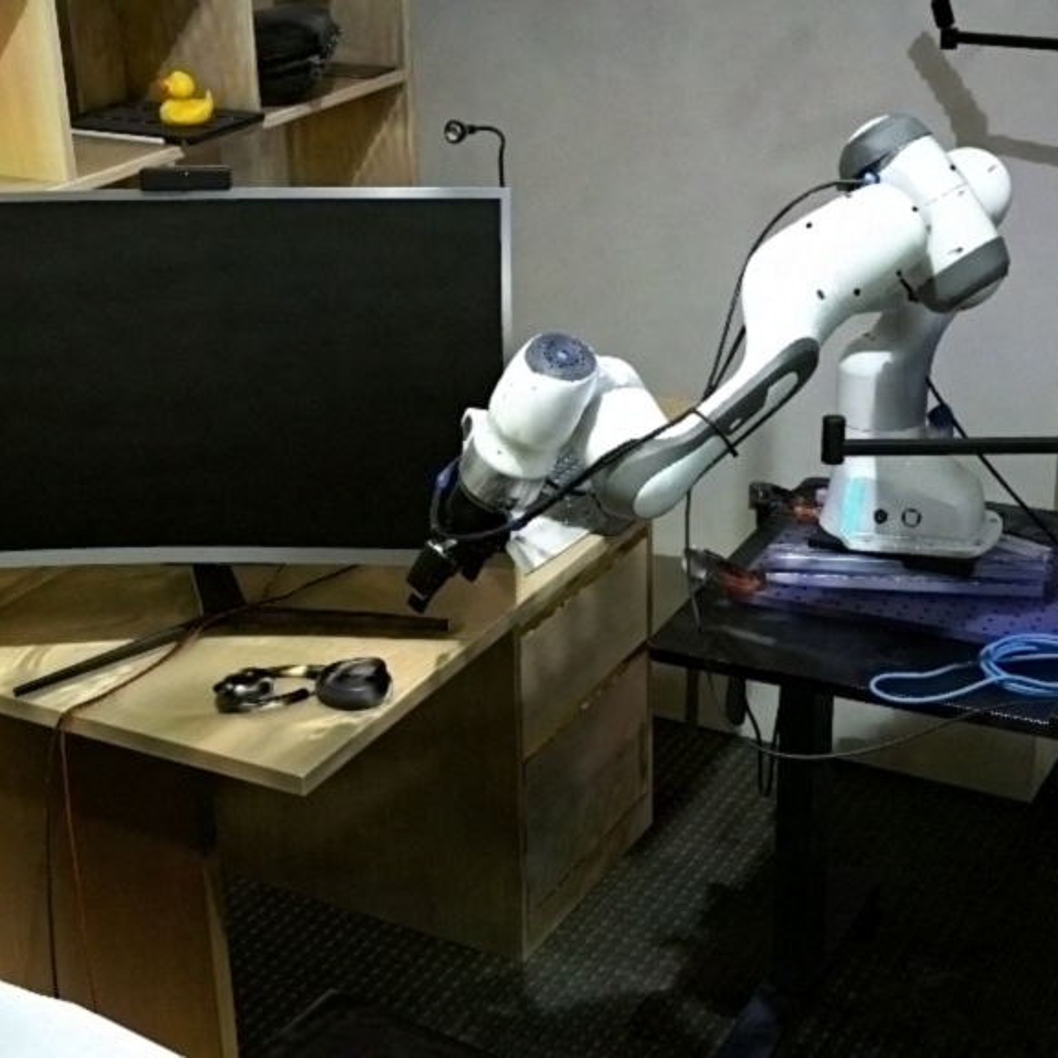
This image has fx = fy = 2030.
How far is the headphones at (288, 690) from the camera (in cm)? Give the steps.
Physical size ≈ 18.6 cm
Edges: (227, 696), (393, 680)
Size in pixels = √((393 - 227)² + (696 - 680)²) = 167 px
Distance from the camera = focal length · physical size / size in pixels = 2030 · 18.6 / 167 = 226.1 cm
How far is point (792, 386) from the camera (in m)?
2.016
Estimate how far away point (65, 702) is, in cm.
229.6
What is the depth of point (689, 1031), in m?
2.916
